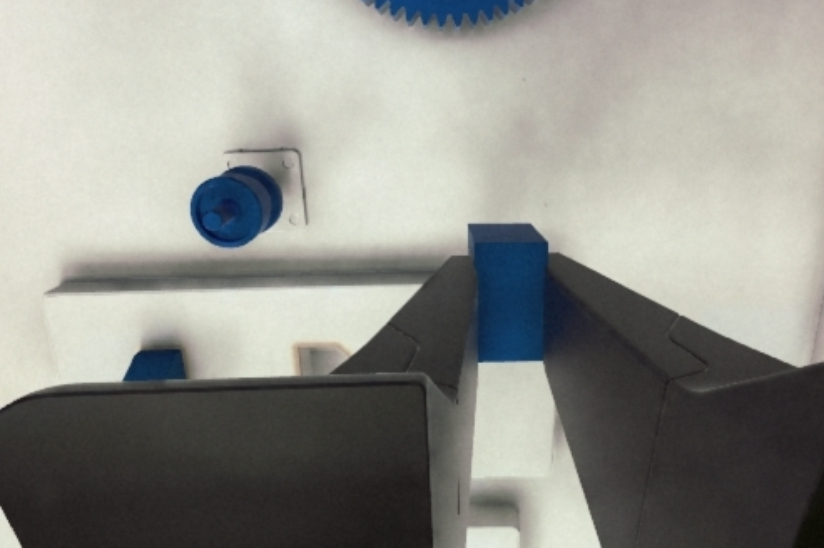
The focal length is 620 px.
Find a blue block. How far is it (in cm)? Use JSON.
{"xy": [517, 261], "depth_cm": 10.0}
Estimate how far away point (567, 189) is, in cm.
14.0
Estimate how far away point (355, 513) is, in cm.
4.2
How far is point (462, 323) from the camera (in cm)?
7.7
